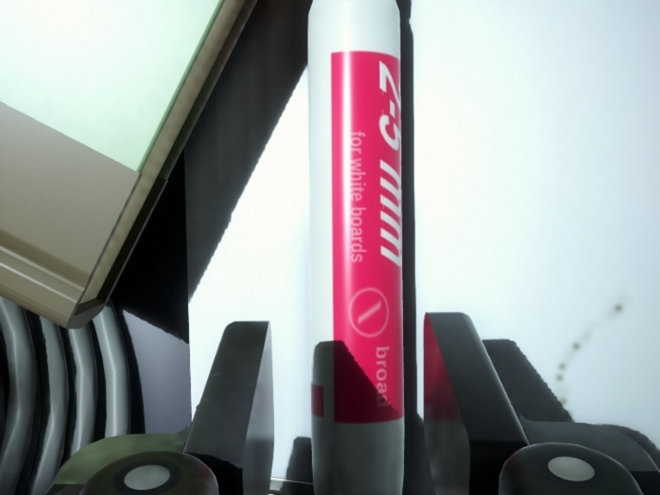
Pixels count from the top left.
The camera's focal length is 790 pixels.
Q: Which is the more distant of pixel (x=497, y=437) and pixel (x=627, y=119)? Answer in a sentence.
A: Pixel (x=627, y=119) is more distant.
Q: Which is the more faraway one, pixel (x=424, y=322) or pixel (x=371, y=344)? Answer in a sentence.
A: Pixel (x=371, y=344), it's more distant.
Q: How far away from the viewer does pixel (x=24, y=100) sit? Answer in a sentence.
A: The camera is 12.7 cm from pixel (x=24, y=100).
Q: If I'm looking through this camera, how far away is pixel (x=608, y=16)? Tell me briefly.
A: Roughly 14.6 cm from the viewpoint.
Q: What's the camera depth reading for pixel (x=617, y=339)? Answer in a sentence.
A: I'd say 14.4 cm.
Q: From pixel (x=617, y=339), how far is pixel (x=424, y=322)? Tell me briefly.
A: Looks like 5.1 cm.
